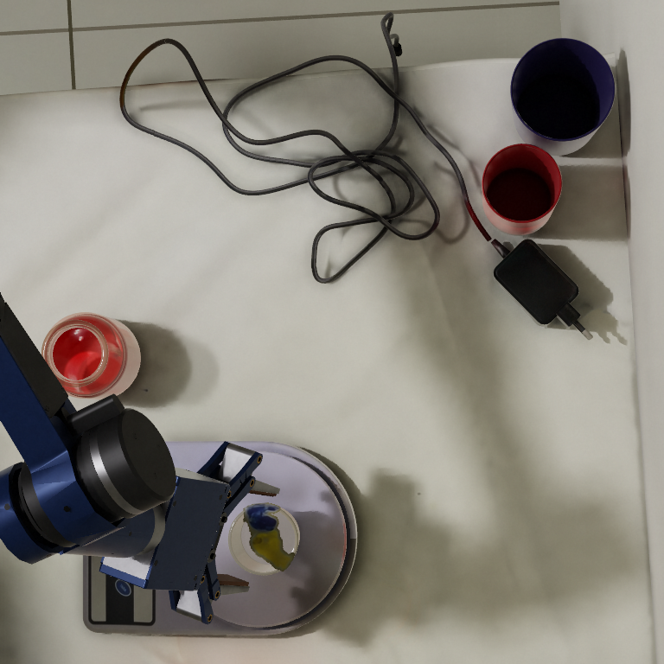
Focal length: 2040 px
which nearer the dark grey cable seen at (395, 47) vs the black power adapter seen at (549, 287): black power adapter
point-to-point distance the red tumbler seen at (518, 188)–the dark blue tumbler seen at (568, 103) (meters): 0.08
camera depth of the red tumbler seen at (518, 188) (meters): 1.70
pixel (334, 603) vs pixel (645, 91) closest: pixel (645, 91)
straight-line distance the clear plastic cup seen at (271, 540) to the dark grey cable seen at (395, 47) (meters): 0.53
